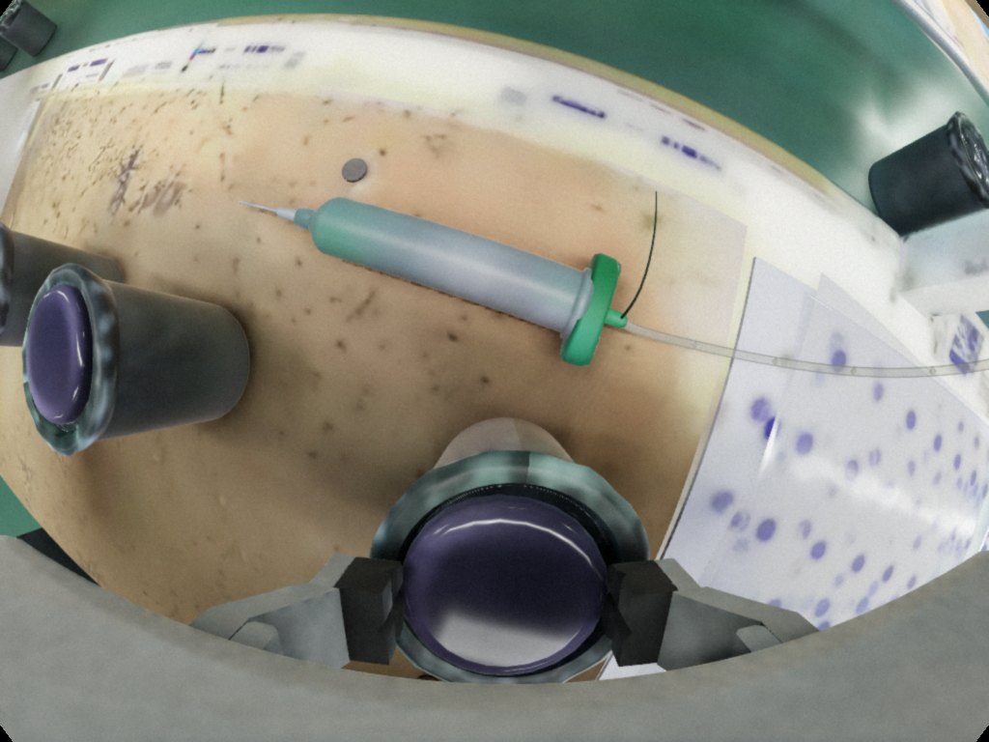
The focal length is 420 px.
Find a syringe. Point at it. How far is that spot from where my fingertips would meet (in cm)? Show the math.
Where the fingertips would meet: pixel (504, 590), depth ≈ 8.4 cm
Syringe: pixel (397, 242), depth ≈ 15.4 cm
Ahead = object depth − fingertip depth = 15.4 − 8.4 = 7.0 cm
Right of the fingertips ≈ -4.0 cm
Down from the fingertips ≈ -9.8 cm
Total distance = √(ahead² + right² + down²) = √(7.0² + (-4.0)² + (-9.8)²) = 12.7 cm
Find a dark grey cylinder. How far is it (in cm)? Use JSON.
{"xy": [141, 373], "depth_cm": 10.6}
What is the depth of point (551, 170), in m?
0.180
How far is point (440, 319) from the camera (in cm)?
18.1
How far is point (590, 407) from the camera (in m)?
0.181
